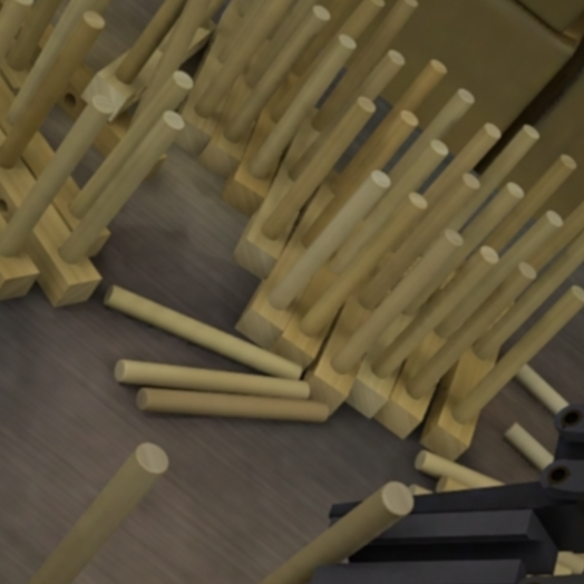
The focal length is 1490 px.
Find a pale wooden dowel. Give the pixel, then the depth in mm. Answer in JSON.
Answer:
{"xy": [393, 503], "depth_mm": 377}

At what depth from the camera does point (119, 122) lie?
0.693m

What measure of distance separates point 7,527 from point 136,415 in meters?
0.088

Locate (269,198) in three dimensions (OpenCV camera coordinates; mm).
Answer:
(-11, -45, 718)

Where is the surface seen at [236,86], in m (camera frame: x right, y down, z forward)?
(-0.028, -0.105, 0.768)

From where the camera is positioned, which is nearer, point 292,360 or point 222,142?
point 292,360

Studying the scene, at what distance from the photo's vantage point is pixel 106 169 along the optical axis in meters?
0.614

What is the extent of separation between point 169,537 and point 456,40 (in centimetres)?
42.6

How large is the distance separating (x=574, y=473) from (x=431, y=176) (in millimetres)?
480

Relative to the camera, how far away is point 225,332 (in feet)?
2.166

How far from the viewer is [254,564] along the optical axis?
57.9 cm

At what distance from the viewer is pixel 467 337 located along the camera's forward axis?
2.135ft

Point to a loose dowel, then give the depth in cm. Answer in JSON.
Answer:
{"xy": [542, 455], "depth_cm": 71.3}

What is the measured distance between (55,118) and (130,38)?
97 mm

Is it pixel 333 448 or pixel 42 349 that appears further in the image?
pixel 333 448

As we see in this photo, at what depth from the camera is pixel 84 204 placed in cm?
62.6

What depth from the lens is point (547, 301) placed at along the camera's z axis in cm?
82.5

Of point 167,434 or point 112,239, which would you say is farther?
point 112,239

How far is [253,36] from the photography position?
27.43 inches
